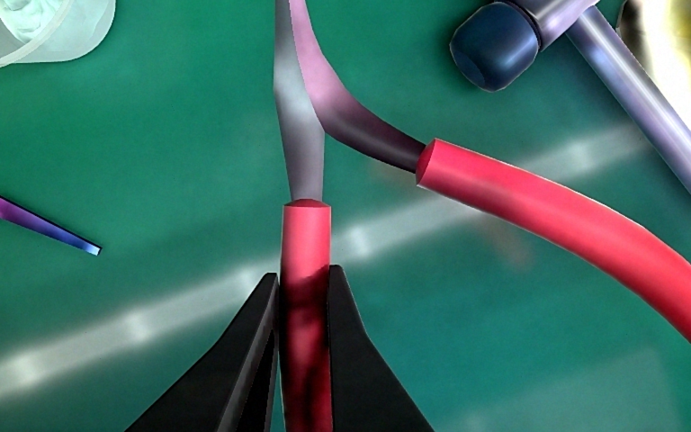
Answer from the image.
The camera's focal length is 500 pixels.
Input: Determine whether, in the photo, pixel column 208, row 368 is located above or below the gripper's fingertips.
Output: Pixel column 208, row 368 appears below the gripper's fingertips in the photo.
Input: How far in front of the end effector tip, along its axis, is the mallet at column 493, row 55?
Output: Roughly 78 millimeters ahead of the tips.
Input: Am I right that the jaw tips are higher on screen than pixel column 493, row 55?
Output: No.
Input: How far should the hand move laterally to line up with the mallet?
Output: It comes to 64 millimeters to the right.
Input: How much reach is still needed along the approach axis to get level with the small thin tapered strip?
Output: That'd be 57 millimeters.
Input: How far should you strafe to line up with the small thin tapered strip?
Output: Estimate: 109 millimeters to the left.
